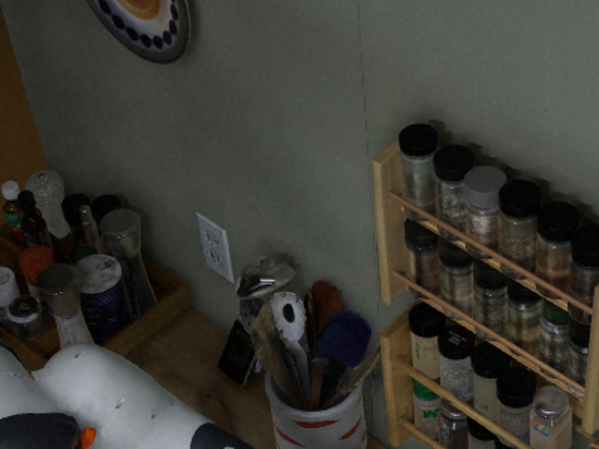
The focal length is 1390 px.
How far off is the spot at pixel <36, 440> from whoever took this picture?
A. 12.0 ft
B. 7.4 ft
C. 2.8 ft
D. 4.5 ft
D
How far off is the spot at pixel <126, 150> from whoever took this picture?
A. 4.7 ft
B. 7.4 ft
B
How far off is the spot at pixel <415, 129> from whoever took this picture?
A. 16.9 ft
B. 7.5 ft
C. 11.3 ft
D. 5.0 ft
D
How far off is the spot at pixel <315, 256> from whoever took this picture?
A. 3.0 ft
B. 6.5 ft
B
How far off is the spot at pixel <210, 198> from whoever took this picture?
A. 4.2 ft
B. 2.5 ft
C. 1.5 ft
D. 6.9 ft
D
How far off is the spot at pixel <271, 301> from whoever took this picture?
A. 6.5 ft
B. 2.9 ft
A
Range to the spot at pixel <174, 365>?
A. 3.5 ft
B. 7.5 ft
C. 1.6 ft
D. 0.7 ft
B
